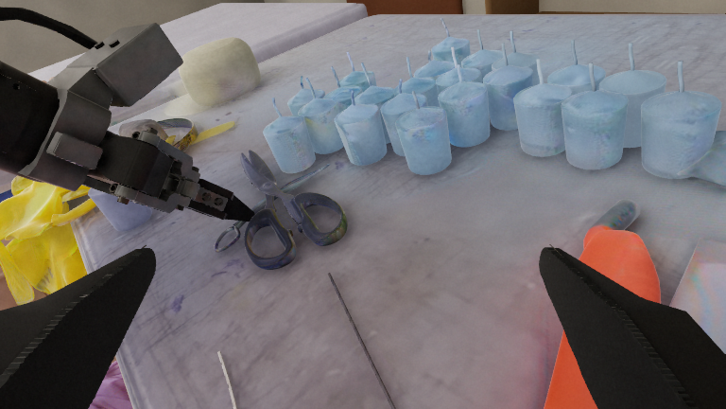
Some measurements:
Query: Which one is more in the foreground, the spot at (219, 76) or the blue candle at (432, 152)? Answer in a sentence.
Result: Of the two, the spot at (219, 76) and the blue candle at (432, 152), the one nearest the camera is the blue candle at (432, 152).
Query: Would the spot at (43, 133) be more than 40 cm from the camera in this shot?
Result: No.
